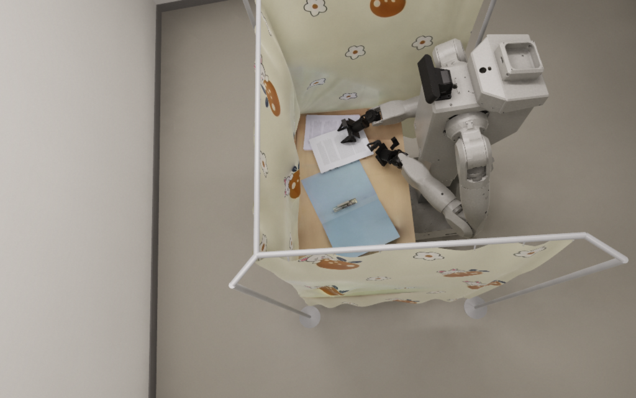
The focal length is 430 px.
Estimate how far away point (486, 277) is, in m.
1.60
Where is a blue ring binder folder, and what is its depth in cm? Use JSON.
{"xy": [353, 205], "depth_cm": 218.8}
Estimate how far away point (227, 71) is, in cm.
344.3
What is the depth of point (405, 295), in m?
2.15
